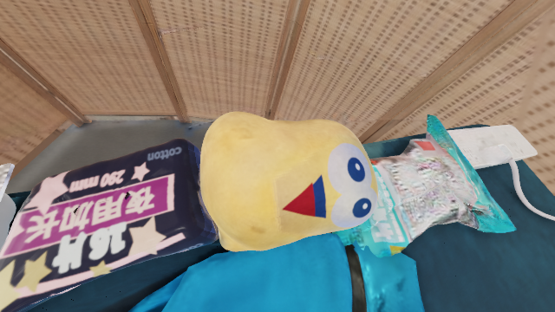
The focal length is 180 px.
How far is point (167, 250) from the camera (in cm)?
12.2
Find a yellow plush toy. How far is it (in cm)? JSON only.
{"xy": [257, 155], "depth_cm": 11.4}
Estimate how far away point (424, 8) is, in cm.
45.7
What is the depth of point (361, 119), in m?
0.789
